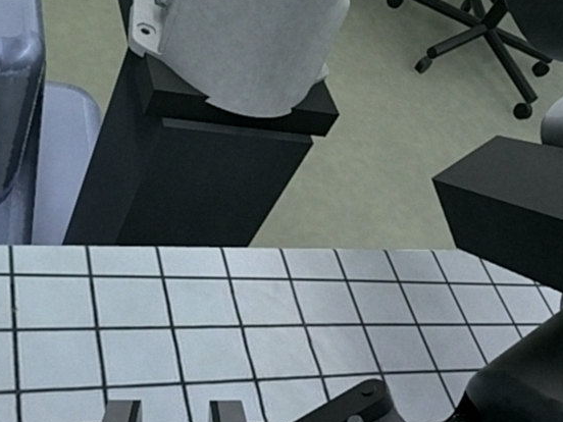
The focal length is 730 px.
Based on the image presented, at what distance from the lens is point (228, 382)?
44.2 centimetres

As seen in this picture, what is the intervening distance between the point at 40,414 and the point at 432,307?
1.017 ft

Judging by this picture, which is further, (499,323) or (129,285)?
(499,323)

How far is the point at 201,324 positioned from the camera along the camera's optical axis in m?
0.462

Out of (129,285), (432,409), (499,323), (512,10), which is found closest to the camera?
(512,10)

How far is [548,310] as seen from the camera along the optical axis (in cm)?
62.3

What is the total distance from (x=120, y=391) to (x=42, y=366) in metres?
0.047

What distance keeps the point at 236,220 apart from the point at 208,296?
226 millimetres

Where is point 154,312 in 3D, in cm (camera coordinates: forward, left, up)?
(45.2, 8.0, -6.4)

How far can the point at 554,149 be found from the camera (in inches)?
7.89

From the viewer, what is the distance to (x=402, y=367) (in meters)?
0.512

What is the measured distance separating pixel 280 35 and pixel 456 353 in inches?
10.61

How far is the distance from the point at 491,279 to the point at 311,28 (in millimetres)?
254

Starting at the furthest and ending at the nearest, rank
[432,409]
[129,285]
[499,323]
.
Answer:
1. [499,323]
2. [432,409]
3. [129,285]

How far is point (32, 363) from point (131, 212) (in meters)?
0.267

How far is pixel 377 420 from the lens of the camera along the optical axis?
243mm

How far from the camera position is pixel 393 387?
1.628ft

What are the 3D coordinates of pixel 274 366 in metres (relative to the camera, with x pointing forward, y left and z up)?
(0.465, 0.005, -0.100)

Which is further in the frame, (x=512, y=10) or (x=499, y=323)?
(x=499, y=323)

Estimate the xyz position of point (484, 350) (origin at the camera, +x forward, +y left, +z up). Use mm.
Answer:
(559, -151, -105)

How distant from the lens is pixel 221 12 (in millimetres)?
545

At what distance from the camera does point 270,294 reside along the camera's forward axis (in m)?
0.504
